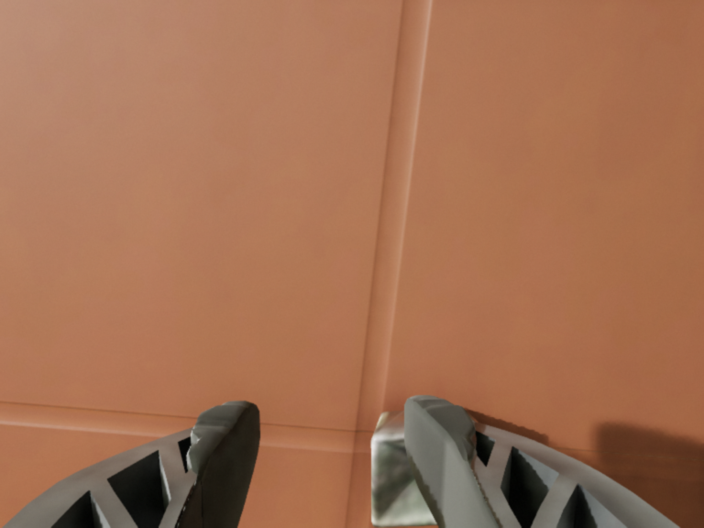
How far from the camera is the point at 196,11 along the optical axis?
14.2 centimetres

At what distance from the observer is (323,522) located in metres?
0.18

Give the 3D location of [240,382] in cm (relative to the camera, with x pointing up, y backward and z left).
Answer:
(-2.9, -16.6, 2.7)

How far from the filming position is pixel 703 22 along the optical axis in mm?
143

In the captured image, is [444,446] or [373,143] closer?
[444,446]

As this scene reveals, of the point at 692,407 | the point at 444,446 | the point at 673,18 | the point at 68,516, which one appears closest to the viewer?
the point at 68,516

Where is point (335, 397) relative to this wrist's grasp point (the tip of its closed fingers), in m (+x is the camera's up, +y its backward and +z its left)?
(-0.001, -0.046, 0.001)

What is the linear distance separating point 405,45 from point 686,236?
0.08 metres

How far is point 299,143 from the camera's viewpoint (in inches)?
5.90

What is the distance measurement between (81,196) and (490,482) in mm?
114

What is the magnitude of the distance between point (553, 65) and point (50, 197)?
0.12 metres

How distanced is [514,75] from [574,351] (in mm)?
67

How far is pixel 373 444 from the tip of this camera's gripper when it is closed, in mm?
34

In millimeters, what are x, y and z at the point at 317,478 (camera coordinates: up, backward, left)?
(-55, -173, 9)

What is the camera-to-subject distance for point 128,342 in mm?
163

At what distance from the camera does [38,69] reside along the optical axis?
0.477 feet

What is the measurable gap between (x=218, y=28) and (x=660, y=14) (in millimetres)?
93

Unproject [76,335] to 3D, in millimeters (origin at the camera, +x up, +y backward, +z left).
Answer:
(-17, -162, 66)

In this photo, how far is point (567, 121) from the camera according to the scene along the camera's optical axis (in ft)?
0.49

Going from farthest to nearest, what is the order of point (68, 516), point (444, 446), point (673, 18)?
1. point (673, 18)
2. point (444, 446)
3. point (68, 516)

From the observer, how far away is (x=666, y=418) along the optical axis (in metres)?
0.17

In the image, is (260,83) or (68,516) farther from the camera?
(260,83)

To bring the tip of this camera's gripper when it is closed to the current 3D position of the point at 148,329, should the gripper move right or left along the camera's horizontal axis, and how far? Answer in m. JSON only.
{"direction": "left", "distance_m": 0.046}

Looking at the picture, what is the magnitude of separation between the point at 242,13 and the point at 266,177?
3.5 cm

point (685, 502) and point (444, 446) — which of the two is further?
point (685, 502)

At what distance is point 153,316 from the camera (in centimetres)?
16.1

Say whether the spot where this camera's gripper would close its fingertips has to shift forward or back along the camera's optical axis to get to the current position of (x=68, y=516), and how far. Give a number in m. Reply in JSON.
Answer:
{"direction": "back", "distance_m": 0.045}
